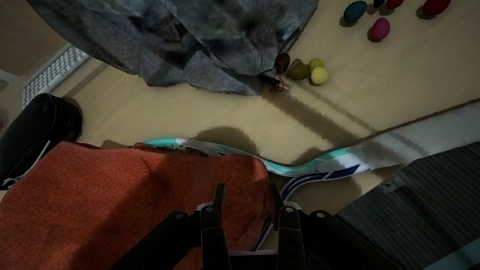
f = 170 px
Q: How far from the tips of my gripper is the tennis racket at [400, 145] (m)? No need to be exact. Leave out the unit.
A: 0.16
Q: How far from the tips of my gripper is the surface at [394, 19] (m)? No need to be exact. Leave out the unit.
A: 0.32
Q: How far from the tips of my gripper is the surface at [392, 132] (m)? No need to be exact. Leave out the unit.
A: 0.17
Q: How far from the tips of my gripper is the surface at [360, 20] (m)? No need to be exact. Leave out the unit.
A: 0.31
